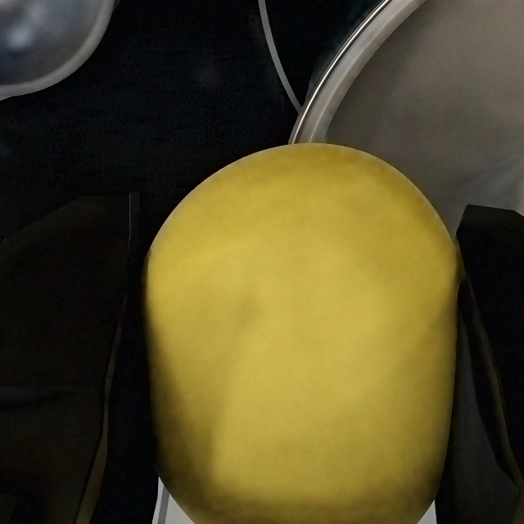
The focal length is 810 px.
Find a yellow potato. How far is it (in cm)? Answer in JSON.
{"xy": [302, 330], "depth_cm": 6.2}
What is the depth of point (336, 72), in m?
0.100
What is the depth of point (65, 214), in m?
0.075
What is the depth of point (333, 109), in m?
0.105
